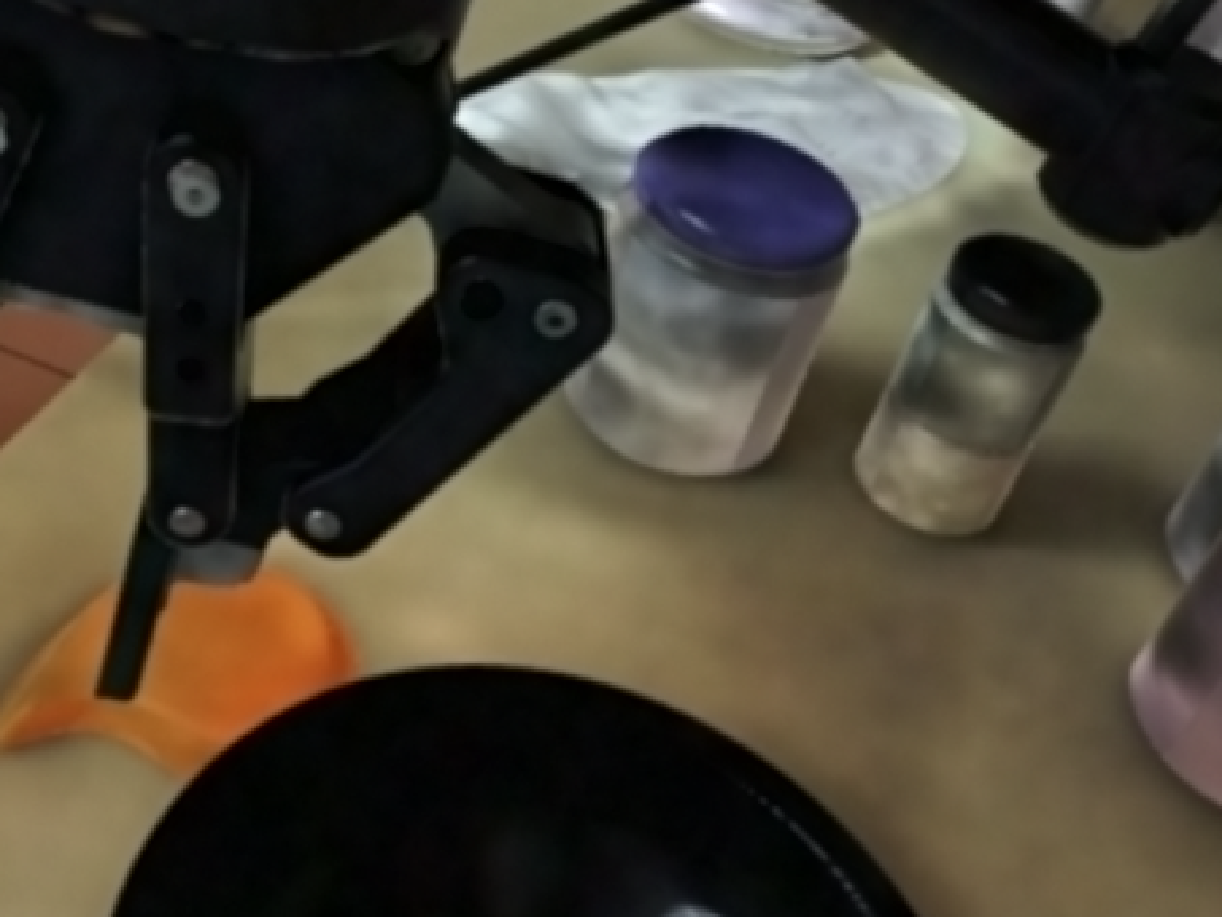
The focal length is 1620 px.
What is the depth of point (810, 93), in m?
0.804
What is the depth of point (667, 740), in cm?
40.9
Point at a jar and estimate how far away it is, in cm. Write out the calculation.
Position in the image: (1021, 365)
Opposite edges: (906, 524), (1046, 244)
Size in the image = √((1046 - 906)² + (524 - 244)²) = 313 px
Actual size ≈ 10.5 cm
Depth = focal length · actual size / size in the image = 1620 · 10.5 / 313 = 54.3 cm
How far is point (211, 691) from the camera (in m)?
0.428
